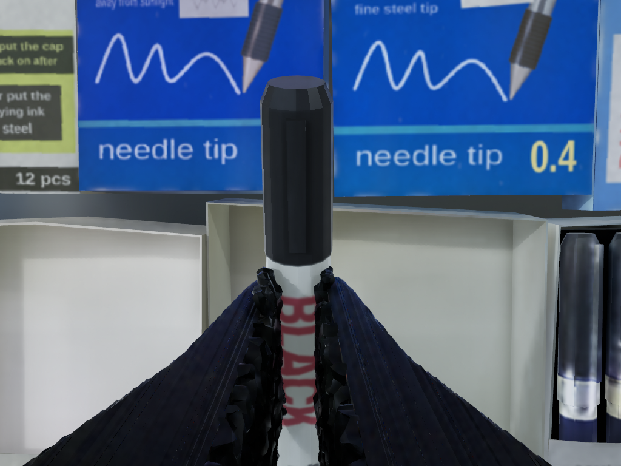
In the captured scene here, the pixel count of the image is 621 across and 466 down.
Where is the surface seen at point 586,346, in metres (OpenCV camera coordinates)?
(0.084, 0.034, 0.175)

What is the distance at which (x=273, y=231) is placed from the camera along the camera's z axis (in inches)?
3.23

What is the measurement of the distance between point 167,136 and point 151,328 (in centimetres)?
7.2

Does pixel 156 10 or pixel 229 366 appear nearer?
pixel 229 366

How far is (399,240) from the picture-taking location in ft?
0.654

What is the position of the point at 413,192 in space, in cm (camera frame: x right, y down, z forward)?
(3.1, -1.2, 17.2)

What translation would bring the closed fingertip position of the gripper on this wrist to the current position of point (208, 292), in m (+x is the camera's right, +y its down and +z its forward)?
(-0.029, 0.005, 0.076)

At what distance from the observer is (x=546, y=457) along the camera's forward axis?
0.171m

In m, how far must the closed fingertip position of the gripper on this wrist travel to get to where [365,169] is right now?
0.083

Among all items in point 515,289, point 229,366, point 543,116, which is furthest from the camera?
point 515,289

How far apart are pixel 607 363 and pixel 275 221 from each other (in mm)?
147

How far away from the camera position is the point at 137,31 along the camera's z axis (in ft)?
0.569

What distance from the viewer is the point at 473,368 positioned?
200mm

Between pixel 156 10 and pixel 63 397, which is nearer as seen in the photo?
pixel 156 10

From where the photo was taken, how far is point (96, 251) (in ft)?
0.675

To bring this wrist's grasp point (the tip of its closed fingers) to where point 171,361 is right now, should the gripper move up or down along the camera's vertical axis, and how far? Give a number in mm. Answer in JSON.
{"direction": "down", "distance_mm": 34}

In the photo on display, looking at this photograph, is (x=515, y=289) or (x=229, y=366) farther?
(x=515, y=289)

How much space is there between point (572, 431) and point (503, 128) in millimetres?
96

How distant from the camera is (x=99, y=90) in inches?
6.90

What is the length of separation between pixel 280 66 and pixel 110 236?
87mm

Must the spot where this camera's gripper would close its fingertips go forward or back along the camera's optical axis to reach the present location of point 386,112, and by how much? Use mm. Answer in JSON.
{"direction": "forward", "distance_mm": 73}

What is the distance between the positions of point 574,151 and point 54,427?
0.654 feet

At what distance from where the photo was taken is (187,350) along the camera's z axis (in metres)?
0.063

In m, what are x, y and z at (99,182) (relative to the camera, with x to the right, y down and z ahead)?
(-0.065, -0.016, 0.177)

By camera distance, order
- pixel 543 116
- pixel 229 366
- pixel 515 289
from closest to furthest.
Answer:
pixel 229 366 < pixel 543 116 < pixel 515 289

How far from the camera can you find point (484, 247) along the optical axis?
0.198 m

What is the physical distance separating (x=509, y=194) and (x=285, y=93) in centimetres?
11.6
